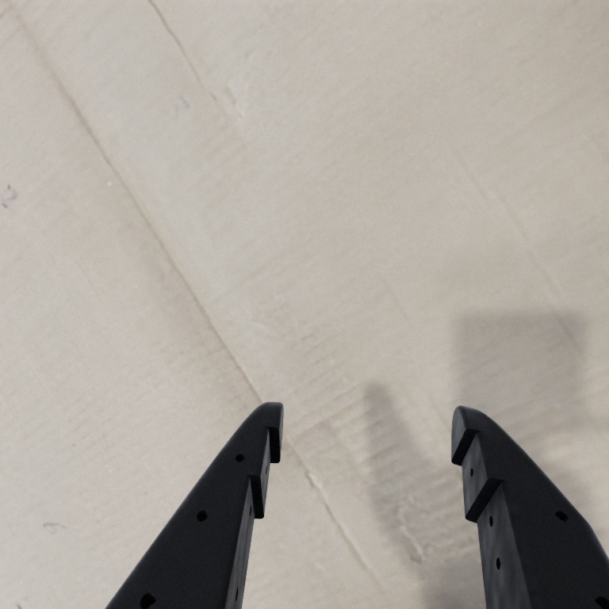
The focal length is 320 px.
Operator: Which has the lower depth value, the surface at (396, 132) or the surface at (235, 348)?
Robot: the surface at (396, 132)
Operator: Checking: how far is the surface at (259, 464) from my camera right now? A rough figure will do.
Robot: 0.05 meters
Operator: How much larger is the depth of the surface at (83, 373) than that of the surface at (450, 591)? A rough figure will do.
Robot: 0.03 meters
